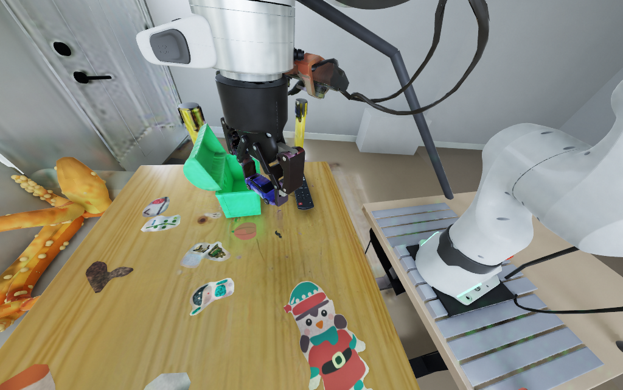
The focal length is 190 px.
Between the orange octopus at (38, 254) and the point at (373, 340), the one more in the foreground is the point at (373, 340).
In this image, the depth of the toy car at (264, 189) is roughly 297 mm.
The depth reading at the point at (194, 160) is 294 mm.
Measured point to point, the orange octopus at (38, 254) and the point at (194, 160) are 1103 mm apart.
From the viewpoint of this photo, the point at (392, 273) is 1168 mm away.
